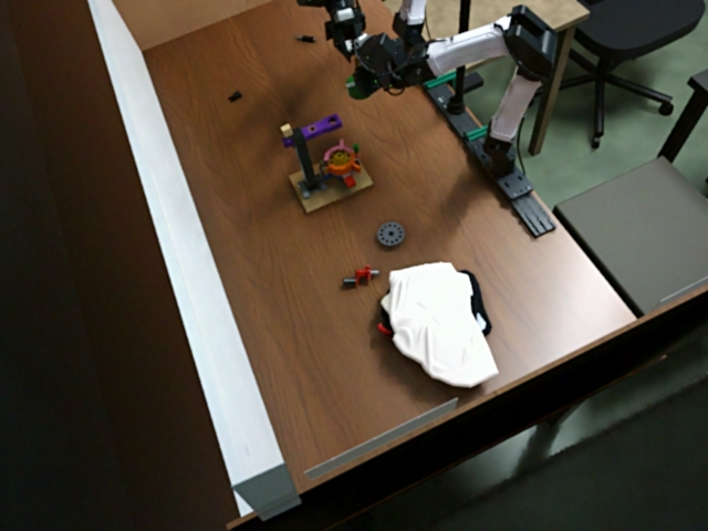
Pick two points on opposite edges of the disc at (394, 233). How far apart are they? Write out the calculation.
Actual size: about 6.9 cm
Opposite edges: (377, 233), (404, 233)
Size in the image = 404 - 377 = 27 px
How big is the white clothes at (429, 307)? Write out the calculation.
Actual size: about 27.9 cm
Opposite edges: (417, 266), (454, 385)
Size in the image = sqrt((454 - 417)^2 + (385 - 266)^2) = 125 px
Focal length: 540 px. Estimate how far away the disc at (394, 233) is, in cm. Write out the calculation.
Depth = focal length * actual size / size in the image = 540 * 6.9 / 27 = 138.0 cm
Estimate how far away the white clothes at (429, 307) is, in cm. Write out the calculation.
Depth = focal length * actual size / size in the image = 540 * 27.9 / 125 = 120.5 cm
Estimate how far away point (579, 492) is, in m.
1.73
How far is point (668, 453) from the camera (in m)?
1.76
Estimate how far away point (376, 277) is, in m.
1.35
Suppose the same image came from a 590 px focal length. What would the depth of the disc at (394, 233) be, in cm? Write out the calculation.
Depth = focal length * actual size / size in the image = 590 * 6.9 / 27 = 150.8 cm
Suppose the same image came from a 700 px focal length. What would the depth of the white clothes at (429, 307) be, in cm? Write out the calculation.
Depth = focal length * actual size / size in the image = 700 * 27.9 / 125 = 156.2 cm
